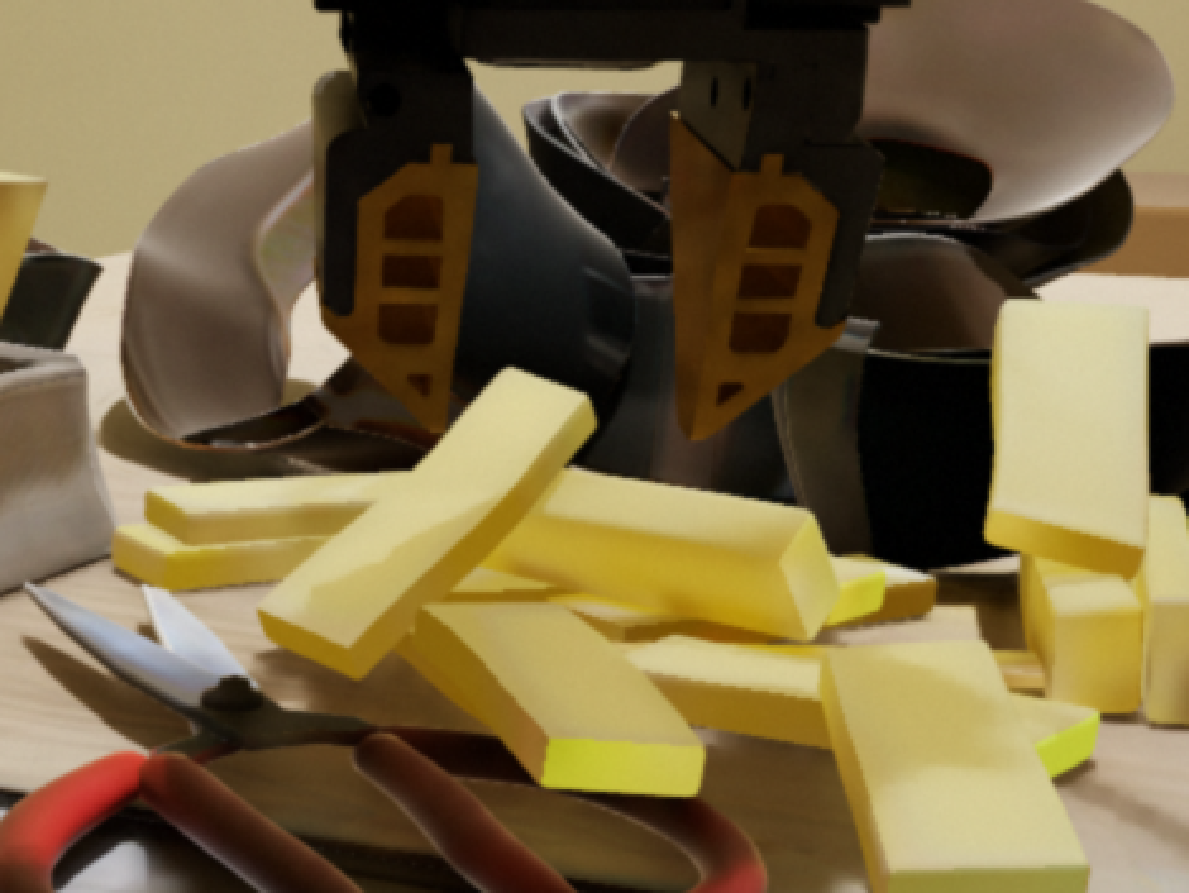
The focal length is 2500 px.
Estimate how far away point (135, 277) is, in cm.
79.2
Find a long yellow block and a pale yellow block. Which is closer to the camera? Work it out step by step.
Long yellow block: at (570, 722), depth ≈ 43.1 cm
Pale yellow block: at (1096, 484), depth ≈ 53.6 cm
Compare the depths: 43.1 < 53.6
Answer: long yellow block
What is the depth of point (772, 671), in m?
0.495
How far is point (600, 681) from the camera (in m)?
0.457
